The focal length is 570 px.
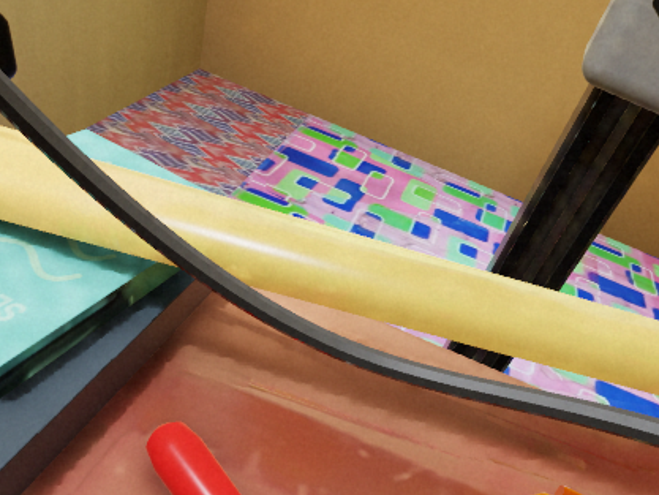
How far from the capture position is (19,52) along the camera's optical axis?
5.557ft

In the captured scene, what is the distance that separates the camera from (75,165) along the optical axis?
8.0 centimetres

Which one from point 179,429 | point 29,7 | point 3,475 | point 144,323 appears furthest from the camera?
point 29,7

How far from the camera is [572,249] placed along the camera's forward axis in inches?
30.21

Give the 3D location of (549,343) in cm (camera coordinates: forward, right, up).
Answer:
(24.7, 9.8, -4.5)

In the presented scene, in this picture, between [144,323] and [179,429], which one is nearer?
[179,429]

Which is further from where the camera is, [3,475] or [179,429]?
[179,429]

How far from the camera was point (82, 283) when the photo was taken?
0.28 meters

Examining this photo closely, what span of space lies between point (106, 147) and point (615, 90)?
473 mm

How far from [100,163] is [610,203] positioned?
2.087 ft

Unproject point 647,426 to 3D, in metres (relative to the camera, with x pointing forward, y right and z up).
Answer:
(0.070, 0.041, -0.024)

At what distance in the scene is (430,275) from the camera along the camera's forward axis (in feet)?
0.85

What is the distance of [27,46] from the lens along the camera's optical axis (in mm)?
1714

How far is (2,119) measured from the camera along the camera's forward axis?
5.612 feet

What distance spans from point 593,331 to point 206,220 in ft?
0.60

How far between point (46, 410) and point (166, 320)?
8.5 centimetres

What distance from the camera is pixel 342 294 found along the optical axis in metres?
0.26
